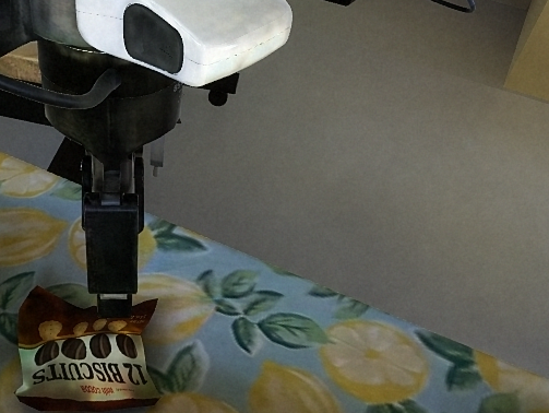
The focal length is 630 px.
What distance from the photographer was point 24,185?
0.547 meters

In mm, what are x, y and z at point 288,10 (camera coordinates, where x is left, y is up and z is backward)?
(-4, 85, -291)

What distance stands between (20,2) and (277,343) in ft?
0.974

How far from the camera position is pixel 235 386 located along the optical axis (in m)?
0.435

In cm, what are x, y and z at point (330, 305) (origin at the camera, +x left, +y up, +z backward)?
(-4.3, -8.0, -50.8)

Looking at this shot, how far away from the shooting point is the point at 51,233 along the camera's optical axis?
0.511 metres

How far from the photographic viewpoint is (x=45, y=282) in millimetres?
471

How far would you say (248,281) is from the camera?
20.14 inches

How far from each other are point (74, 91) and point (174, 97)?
2.12 inches

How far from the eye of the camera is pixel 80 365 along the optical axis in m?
0.399

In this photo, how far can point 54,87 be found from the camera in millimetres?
308

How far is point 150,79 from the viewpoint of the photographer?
0.303 metres
